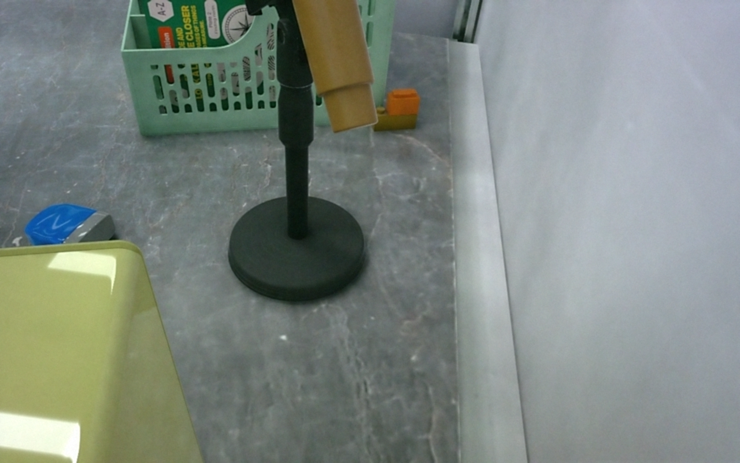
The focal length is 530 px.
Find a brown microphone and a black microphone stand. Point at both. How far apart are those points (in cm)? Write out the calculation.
Brown microphone: pixel (330, 60), depth ≈ 26.5 cm
Black microphone stand: pixel (330, 240), depth ≈ 42.8 cm
Offset in the image plane ≈ 9.3 cm
Depth offset = 42.8 - 26.5 = 16.3 cm
Total distance = √(offset in the image plane² + depth offset²) = √(9.3² + 16.3²) = 18.8 cm
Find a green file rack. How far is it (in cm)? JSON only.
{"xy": [149, 91], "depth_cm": 51.3}
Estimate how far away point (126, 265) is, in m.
0.173
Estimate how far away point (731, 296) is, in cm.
16.8
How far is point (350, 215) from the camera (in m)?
0.456
